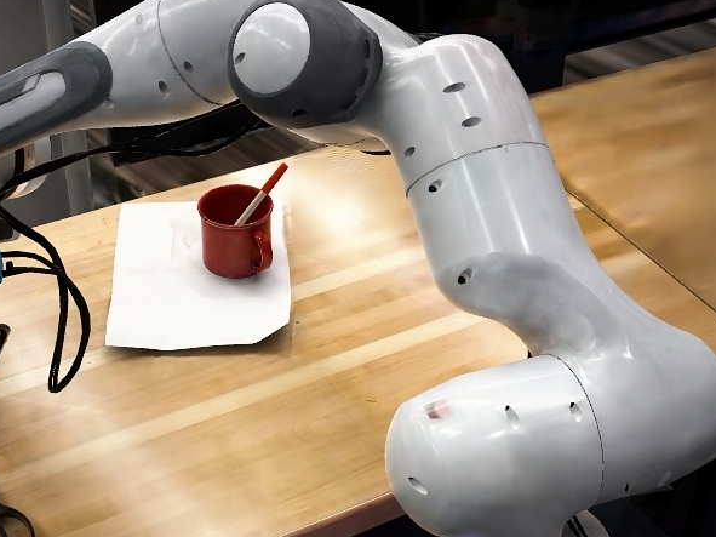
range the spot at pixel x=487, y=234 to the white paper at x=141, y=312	665 mm
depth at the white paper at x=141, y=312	1438 mm
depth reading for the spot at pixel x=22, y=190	1199 mm
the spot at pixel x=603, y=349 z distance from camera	859 mm
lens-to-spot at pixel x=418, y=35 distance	1063 mm
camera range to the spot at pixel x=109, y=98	1048 mm
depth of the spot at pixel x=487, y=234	868 mm
